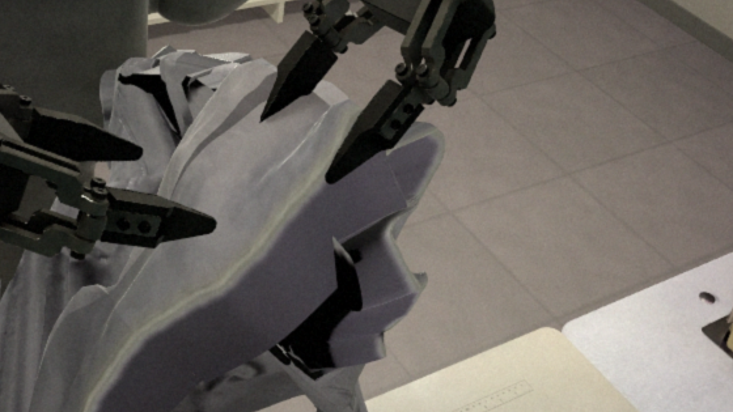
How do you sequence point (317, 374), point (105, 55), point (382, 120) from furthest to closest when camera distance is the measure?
point (105, 55) > point (317, 374) > point (382, 120)

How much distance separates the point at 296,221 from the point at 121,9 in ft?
1.233

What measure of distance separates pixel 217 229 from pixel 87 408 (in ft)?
0.377

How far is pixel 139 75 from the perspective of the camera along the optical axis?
2.265 ft

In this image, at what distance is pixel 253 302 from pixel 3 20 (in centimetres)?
37.3

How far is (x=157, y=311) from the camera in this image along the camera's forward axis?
1.624ft

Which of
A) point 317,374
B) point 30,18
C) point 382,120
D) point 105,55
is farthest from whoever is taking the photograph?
point 105,55

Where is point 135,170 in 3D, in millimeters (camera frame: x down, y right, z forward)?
(-24, -157, 673)

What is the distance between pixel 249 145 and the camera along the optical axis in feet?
1.756

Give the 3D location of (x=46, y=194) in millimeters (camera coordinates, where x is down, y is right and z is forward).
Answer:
(-11, -289, 890)

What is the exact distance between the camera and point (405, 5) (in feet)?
1.668

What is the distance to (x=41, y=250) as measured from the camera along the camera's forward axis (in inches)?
15.75

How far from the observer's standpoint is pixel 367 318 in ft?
1.909

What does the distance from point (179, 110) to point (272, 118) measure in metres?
0.128

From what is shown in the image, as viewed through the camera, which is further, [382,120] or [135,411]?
[135,411]

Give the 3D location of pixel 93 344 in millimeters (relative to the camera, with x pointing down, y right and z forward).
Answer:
(73, -144, 521)

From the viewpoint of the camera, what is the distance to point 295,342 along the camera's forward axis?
628 millimetres

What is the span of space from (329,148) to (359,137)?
0.68 inches

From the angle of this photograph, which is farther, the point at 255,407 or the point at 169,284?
the point at 255,407

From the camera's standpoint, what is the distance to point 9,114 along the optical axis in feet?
1.547

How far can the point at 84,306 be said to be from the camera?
54.1 centimetres

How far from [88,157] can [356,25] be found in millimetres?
163

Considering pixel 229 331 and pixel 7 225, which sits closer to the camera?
pixel 7 225
